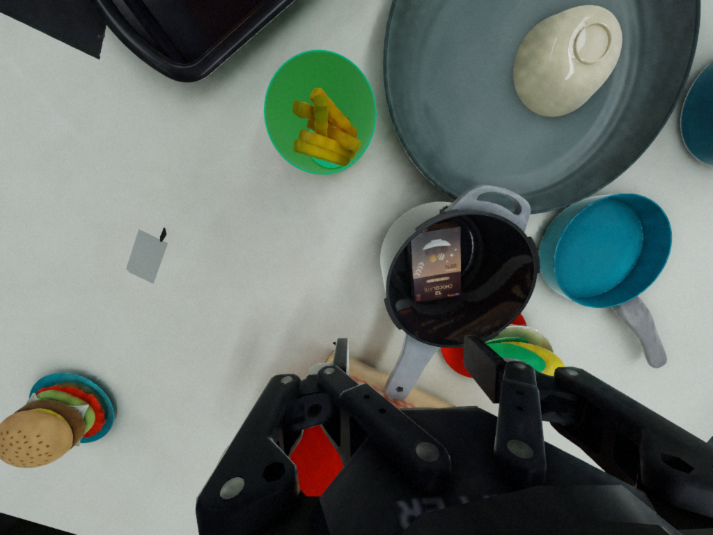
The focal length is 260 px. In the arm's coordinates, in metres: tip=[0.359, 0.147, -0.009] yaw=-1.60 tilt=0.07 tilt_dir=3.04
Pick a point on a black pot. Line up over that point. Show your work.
Black pot: pixel (484, 241)
Spot straight below the gripper: (395, 321)
Offset right in the image ≈ 0.096 m
Offset up in the image ≈ 0.054 m
Image right, in the arm's axes = (cos(yaw), sin(yaw)) = (cos(-1.60), sin(-1.60)) = (-0.029, -1.000)
Image up, in the arm's axes = (-sin(yaw), cos(yaw)) = (1.000, -0.029)
Move = offset right · image right + offset up · image up = 0.096 · (-0.029, -1.000) + 0.054 · (1.000, -0.029) = (0.051, -0.098) m
Goal = tip + move = (0.359, 0.147) + (0.051, -0.098) = (0.410, 0.049) m
Distance to move = √(0.051² + (-0.098)²) = 0.110 m
Already lined up (within 0.02 m)? 0.110 ≥ 0.02, so no
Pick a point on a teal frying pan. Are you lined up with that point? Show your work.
Teal frying pan: pixel (612, 260)
Spot straight below the gripper: (395, 321)
Offset right in the image ≈ 0.244 m
Offset up in the image ≈ 0.029 m
Image right, in the arm's axes = (cos(yaw), sin(yaw)) = (cos(-1.60), sin(-1.60)) = (-0.029, -1.000)
Image up, in the arm's axes = (-sin(yaw), cos(yaw)) = (1.000, -0.029)
Move = offset right · image right + offset up · image up = 0.244 · (-0.029, -1.000) + 0.029 · (1.000, -0.029) = (0.022, -0.245) m
Goal = tip + move = (0.359, 0.147) + (0.022, -0.245) = (0.381, -0.098) m
Distance to move = √(0.022² + (-0.245)²) = 0.246 m
Lined up (within 0.02 m)? 0.246 ≥ 0.02, so no
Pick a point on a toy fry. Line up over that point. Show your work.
Toy fry: pixel (345, 123)
Spot straight below the gripper: (395, 321)
Offset right in the image ≈ -0.039 m
Offset up in the image ≈ 0.163 m
Image right, in the arm's axes = (cos(yaw), sin(yaw)) = (cos(-1.60), sin(-1.60)) = (-0.029, -1.000)
Image up, in the arm's axes = (-sin(yaw), cos(yaw)) = (1.000, -0.029)
Move = offset right · image right + offset up · image up = -0.039 · (-0.029, -1.000) + 0.163 · (1.000, -0.029) = (0.164, 0.034) m
Goal = tip + move = (0.359, 0.147) + (0.164, 0.034) = (0.523, 0.181) m
Distance to move = √(0.164² + 0.034²) = 0.167 m
Already lined up (within 0.02 m)? 0.167 ≥ 0.02, so no
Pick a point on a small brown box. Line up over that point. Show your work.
Small brown box: pixel (424, 253)
Spot straight below the gripper: (395, 321)
Offset right in the image ≈ 0.034 m
Offset up in the image ≈ 0.046 m
Image right, in the arm's axes = (cos(yaw), sin(yaw)) = (cos(-1.60), sin(-1.60)) = (-0.029, -1.000)
Image up, in the arm's axes = (-sin(yaw), cos(yaw)) = (1.000, -0.029)
Move = offset right · image right + offset up · image up = 0.034 · (-0.029, -1.000) + 0.046 · (1.000, -0.029) = (0.045, -0.035) m
Goal = tip + move = (0.359, 0.147) + (0.045, -0.035) = (0.404, 0.112) m
Distance to move = √(0.045² + (-0.035)²) = 0.057 m
Already lined up (within 0.02 m)? 0.057 ≥ 0.02, so no
